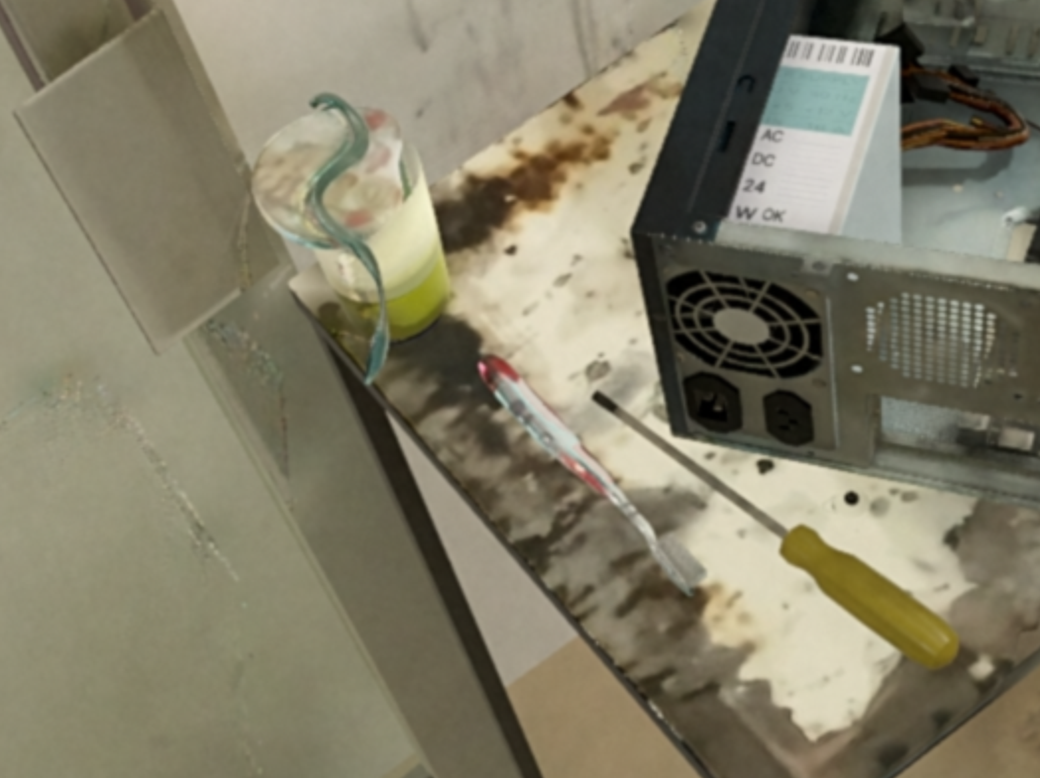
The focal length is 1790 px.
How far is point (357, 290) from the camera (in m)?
0.963
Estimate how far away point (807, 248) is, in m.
0.761
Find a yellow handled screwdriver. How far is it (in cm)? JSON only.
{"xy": [916, 626], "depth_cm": 81.0}
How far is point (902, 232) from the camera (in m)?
0.957
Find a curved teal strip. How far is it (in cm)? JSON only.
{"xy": [359, 129], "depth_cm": 93.2}
